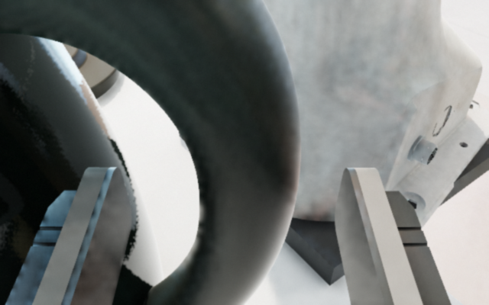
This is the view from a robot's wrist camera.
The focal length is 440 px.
Before grasping the spot at (362, 20), does the gripper need to go left? Write 1 for yes and 0 for no.
0
How far laterally do the gripper fingers have to travel to be aligned with the spot at (289, 292)? Report lengths in mm. Number only. Positive means right.
28
how much do we shift the wrist sideways to center the fingers on the spot at (370, 84)
Report lengths in mm. Number only. Positive means right.
66
How much more must the gripper move forward for its fingers to be level with the spot at (289, 292)? Report lengths in mm. Number only.
56
Is the spot at (370, 84) still farther away than 50 millimeters along the line the tool tip is pointing? Write 1 for yes and 0 for no.
1
Depth of the spot at (362, 20) from the viewer? Report lengths in mm. Number only.
196
